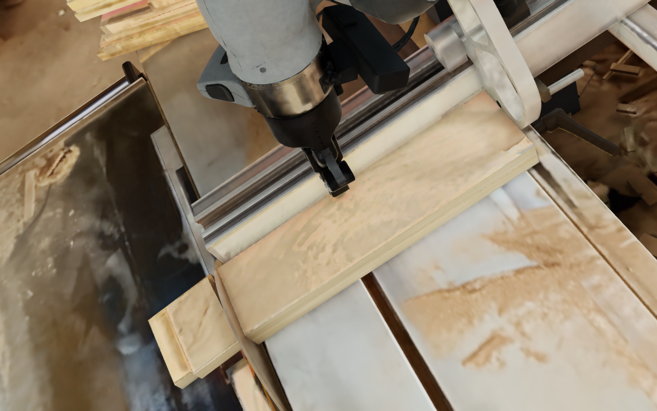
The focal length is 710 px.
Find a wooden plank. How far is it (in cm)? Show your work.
Position in the image: (462, 136)
Opposite edges: (232, 304), (512, 121)
Apparent size = √((512 − 232)² + (304 − 121)²) = 334 px
Actual size ≈ 37.4 cm
Depth = focal length × actual size / apparent size = 710 × 37.4 / 334 = 79.5 cm
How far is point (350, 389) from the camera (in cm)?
74.0
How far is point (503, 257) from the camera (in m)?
0.74
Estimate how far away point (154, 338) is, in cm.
87.3
